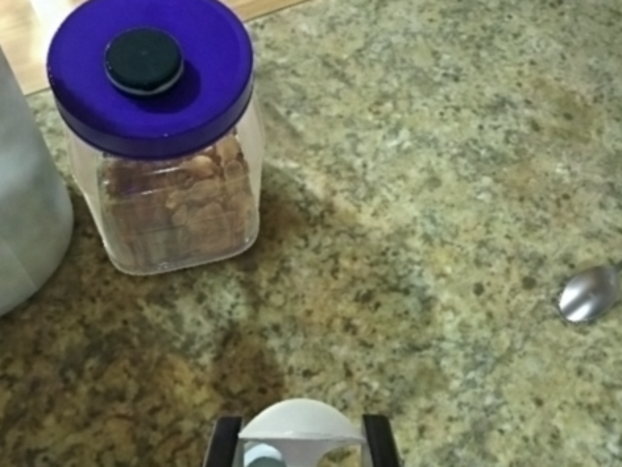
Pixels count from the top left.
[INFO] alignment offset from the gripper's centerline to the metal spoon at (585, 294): 21 cm to the right / 4 cm down
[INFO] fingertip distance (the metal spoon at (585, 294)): 37 cm
